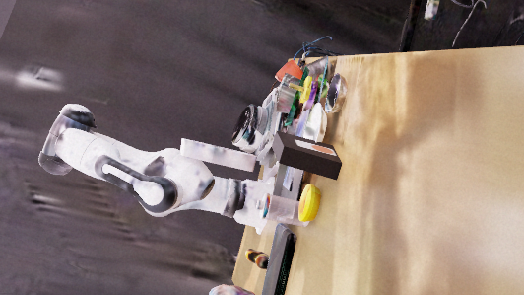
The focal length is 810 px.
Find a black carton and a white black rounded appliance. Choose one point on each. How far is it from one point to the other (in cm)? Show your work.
Black carton: at (323, 163), depth ≈ 195.5 cm
White black rounded appliance: at (244, 138), depth ≈ 254.6 cm
Difference across the image ≈ 24.2 cm
Depth difference = 254.6 − 195.5 = 59.1 cm
Distance = √(difference across the image² + depth difference²) = √(24.2² + 59.1²) = 63.9 cm
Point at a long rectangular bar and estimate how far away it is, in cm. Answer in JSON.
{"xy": [281, 263], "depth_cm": 215.8}
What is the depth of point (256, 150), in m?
2.587
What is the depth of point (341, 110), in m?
2.084
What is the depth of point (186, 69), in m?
3.478
